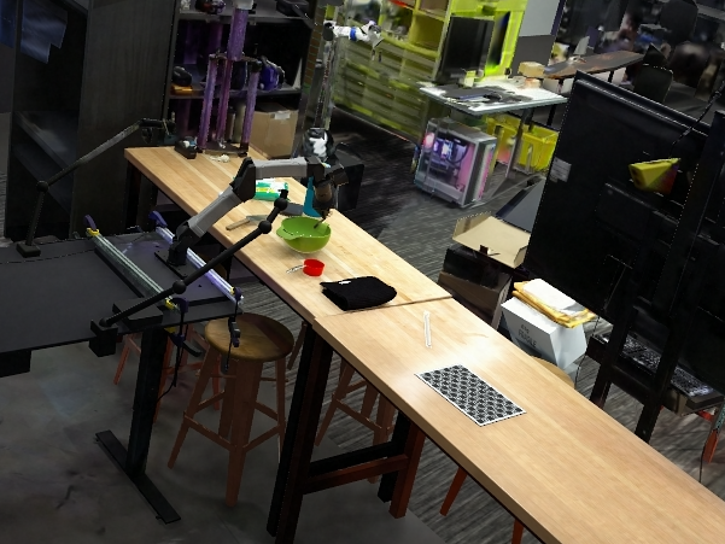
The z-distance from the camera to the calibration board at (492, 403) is 3.1m.
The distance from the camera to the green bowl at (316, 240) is 3.8m.
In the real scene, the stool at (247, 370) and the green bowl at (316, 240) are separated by 0.5m, point to point.
